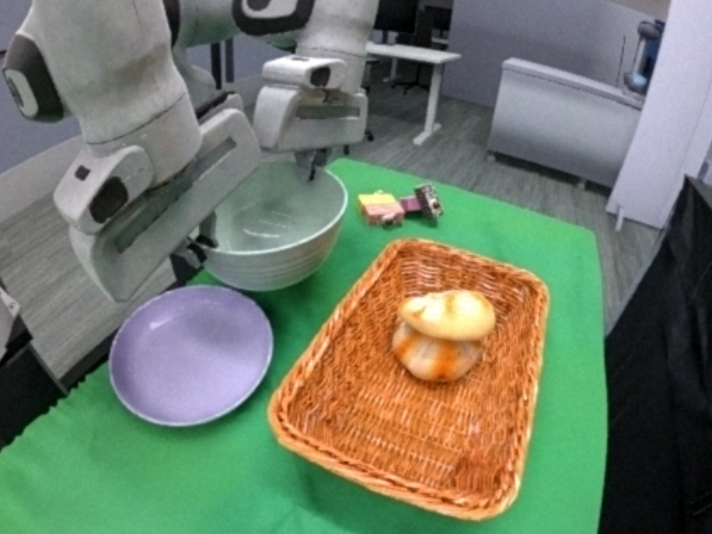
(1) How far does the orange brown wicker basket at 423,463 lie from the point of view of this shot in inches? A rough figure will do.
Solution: 12 inches
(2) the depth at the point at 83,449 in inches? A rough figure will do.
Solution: 12 inches
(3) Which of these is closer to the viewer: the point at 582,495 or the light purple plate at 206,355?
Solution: the point at 582,495
